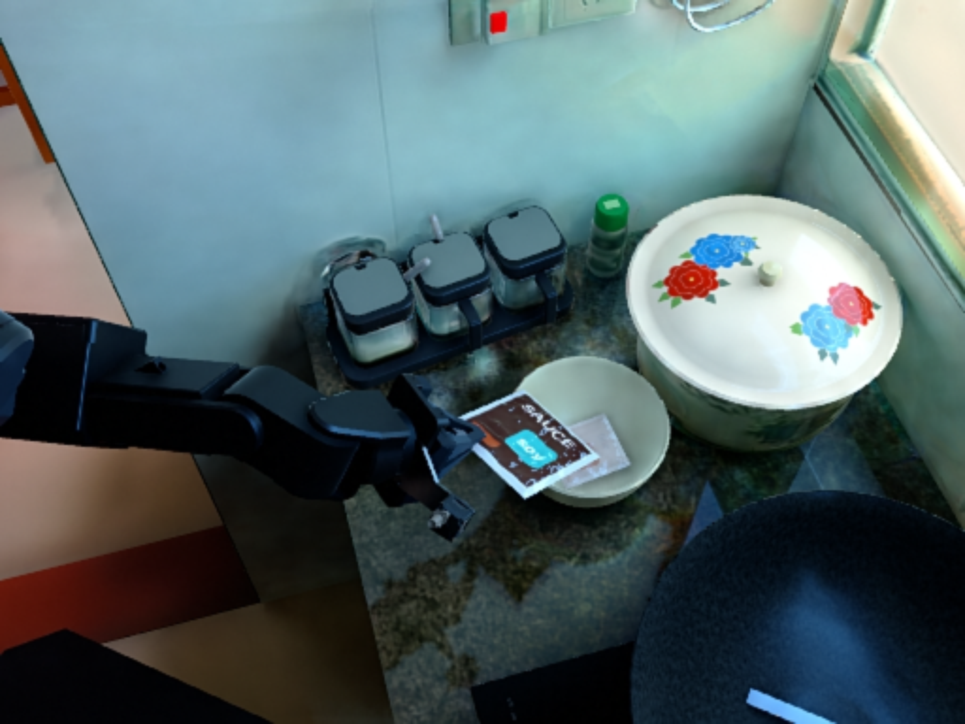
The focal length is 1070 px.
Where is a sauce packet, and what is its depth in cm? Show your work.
Location: (524, 427)
Edge pixels: (485, 405), (561, 477)
Size in pixels = sqrt((561 - 485)^2 + (477 - 405)^2) = 105 px
True size ≈ 10.2 cm
Depth = focal length * true size / size in pixels = 1070 * 10.2 / 105 = 103.9 cm
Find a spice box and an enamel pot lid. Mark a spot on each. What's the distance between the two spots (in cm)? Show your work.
Spice box: at (538, 251), depth ≈ 114.5 cm
Enamel pot lid: at (781, 283), depth ≈ 104.1 cm
Offset in the image plane ≈ 23.4 cm
Depth offset = 114.5 - 104.1 = 10.4 cm
Distance = sqrt(offset in the image plane^2 + depth offset^2) = sqrt(23.4^2 + 10.4^2) = 25.6 cm
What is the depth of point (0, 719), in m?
1.484
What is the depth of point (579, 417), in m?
1.126
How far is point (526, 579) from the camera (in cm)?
103.9
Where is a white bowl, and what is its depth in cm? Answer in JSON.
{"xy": [596, 385], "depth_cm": 111.2}
